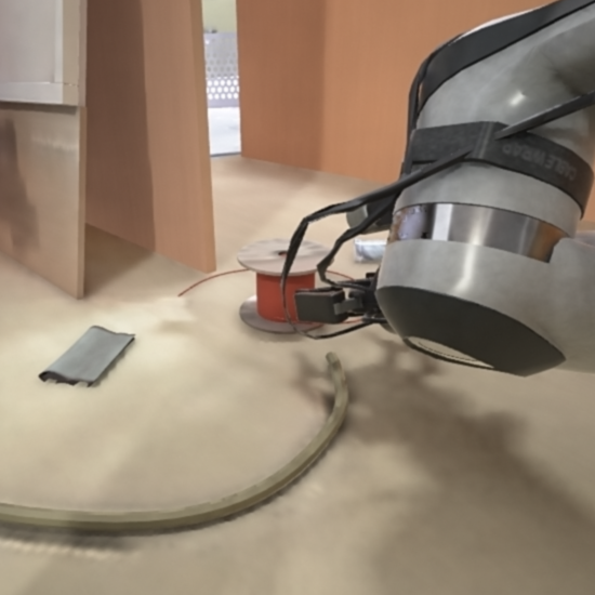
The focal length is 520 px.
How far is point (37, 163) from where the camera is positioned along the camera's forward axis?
71.0 centimetres

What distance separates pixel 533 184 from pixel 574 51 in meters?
0.056

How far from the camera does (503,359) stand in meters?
0.277

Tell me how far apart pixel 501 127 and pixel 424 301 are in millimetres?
89

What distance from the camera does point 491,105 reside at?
270 millimetres

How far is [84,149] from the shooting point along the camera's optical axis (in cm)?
63.3

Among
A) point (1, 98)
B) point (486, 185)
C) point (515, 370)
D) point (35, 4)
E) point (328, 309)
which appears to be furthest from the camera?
point (1, 98)

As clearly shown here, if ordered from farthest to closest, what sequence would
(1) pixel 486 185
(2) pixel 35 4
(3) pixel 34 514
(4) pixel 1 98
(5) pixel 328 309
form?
(4) pixel 1 98 > (2) pixel 35 4 > (5) pixel 328 309 > (3) pixel 34 514 > (1) pixel 486 185

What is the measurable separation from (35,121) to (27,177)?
83 millimetres

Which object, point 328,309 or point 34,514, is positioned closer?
point 34,514

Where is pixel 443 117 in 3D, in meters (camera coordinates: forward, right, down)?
(0.286, 0.075, -0.093)

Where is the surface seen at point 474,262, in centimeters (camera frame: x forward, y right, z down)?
(25.7, 8.4, -1.6)

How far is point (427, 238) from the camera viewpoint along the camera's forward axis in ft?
0.887

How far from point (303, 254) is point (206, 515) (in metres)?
0.347

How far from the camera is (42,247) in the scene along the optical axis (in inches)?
28.85

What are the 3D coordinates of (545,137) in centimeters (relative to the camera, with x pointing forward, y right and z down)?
(26.2, 11.7, -7.5)

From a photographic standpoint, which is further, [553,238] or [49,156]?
[49,156]

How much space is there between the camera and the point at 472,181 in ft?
0.872

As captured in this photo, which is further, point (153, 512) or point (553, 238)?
point (153, 512)

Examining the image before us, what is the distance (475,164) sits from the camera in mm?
267

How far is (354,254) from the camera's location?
2.717 feet

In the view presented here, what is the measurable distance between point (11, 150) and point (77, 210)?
8.48 inches

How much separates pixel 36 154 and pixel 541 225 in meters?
0.673
